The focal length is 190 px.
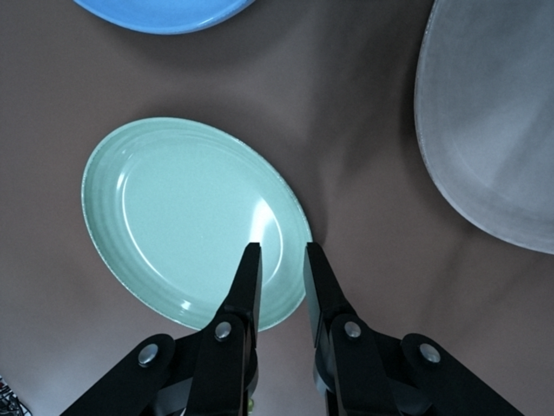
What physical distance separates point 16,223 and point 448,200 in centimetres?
42.9

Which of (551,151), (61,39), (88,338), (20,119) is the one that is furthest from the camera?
(88,338)

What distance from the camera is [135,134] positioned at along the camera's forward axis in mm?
137

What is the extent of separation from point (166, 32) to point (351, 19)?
99mm

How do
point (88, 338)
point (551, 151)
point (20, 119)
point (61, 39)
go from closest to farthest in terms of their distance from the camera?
point (551, 151) → point (61, 39) → point (20, 119) → point (88, 338)

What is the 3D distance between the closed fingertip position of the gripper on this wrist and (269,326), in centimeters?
11.0

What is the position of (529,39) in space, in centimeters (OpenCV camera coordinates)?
(12.1, -8.1, 9.2)

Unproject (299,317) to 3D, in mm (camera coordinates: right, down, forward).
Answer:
(24, 115, 203)

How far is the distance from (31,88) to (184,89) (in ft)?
0.46

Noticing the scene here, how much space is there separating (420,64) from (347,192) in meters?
0.08

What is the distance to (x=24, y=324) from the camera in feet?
1.12

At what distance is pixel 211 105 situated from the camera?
13.7cm

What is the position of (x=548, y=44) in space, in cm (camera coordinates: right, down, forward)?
(12.9, -7.8, 9.2)

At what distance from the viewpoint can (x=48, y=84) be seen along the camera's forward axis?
154 mm

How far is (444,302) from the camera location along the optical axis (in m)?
0.16

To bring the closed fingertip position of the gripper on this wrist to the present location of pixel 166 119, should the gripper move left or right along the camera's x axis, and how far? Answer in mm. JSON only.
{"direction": "left", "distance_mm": 71}

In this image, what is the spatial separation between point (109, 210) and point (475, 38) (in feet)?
0.92

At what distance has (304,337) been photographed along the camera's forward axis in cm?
21.3

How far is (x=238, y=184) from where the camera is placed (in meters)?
0.15

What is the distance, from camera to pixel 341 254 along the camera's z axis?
6.44 inches

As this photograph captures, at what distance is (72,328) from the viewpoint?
12.29 inches

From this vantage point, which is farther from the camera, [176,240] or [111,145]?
[176,240]

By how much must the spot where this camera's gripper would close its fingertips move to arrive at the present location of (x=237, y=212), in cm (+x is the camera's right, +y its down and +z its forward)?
(-3.7, -2.3, 6.0)

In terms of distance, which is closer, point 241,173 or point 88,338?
point 241,173

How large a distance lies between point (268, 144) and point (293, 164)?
23mm

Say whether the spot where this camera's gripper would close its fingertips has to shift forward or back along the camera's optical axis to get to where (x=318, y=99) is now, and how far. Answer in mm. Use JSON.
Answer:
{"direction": "forward", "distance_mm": 21}

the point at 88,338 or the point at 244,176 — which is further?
the point at 88,338
